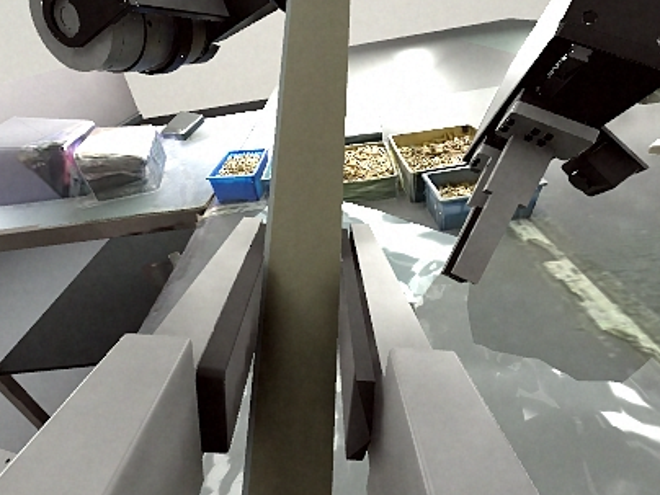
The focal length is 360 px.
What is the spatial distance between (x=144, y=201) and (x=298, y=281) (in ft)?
2.67

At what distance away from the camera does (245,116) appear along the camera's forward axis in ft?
4.19

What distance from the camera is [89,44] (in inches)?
8.21

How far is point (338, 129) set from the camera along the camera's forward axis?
69 mm

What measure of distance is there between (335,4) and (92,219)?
2.673 ft

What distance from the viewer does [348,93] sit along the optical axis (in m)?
1.35

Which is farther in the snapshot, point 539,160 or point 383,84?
point 383,84

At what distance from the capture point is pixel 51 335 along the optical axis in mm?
1087

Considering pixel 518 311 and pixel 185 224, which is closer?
pixel 518 311

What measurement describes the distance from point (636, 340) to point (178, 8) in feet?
1.53

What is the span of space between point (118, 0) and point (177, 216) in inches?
21.97

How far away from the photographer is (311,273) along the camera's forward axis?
2.47 inches

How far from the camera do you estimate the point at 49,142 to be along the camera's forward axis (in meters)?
0.78

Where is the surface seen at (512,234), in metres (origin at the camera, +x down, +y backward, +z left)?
(-0.020, -0.506, -0.244)

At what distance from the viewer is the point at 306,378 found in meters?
0.06

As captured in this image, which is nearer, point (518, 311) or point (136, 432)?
point (136, 432)

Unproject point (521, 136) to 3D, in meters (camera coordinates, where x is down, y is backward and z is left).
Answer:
(-0.057, -0.187, -0.096)

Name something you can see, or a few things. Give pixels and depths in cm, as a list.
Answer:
- long gray bar (301, 423): 5.8 cm
